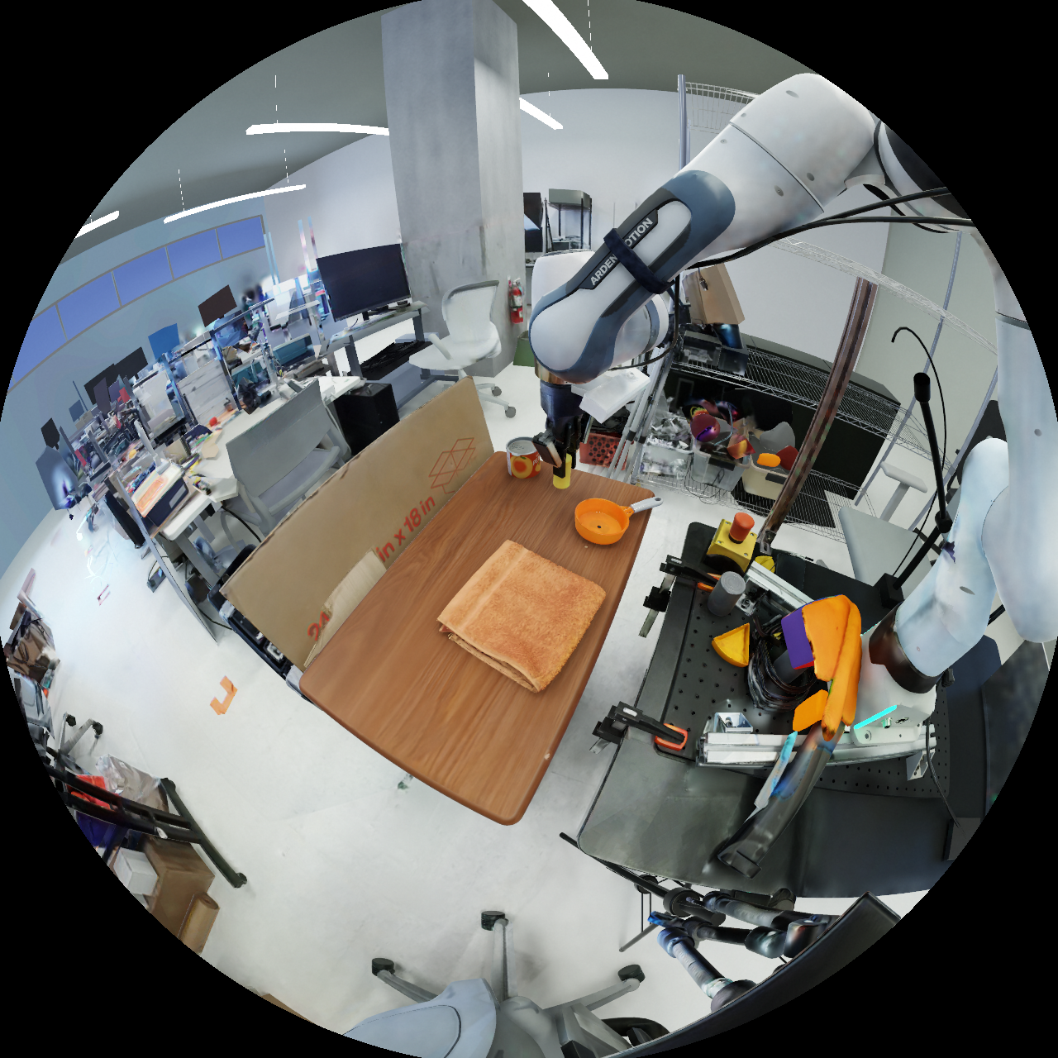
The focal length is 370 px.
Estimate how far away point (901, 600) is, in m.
0.47
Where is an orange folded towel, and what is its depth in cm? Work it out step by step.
Pixel: (535, 617)
Opposite edges: (468, 579), (576, 645)
Size in the image = √((576 − 468)² + (645 − 579)²) = 127 px
Real size ≈ 16.9 cm
Depth = focal length × real size ÷ size in the image = 370 × 16.9 ÷ 127 = 49.2 cm
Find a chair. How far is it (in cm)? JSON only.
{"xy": [269, 472], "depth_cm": 103.4}
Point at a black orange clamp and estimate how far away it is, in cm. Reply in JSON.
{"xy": [617, 727], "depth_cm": 44.2}
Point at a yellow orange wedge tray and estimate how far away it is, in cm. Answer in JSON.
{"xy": [736, 651], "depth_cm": 46.9}
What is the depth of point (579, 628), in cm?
45.6
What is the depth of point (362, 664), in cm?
44.7
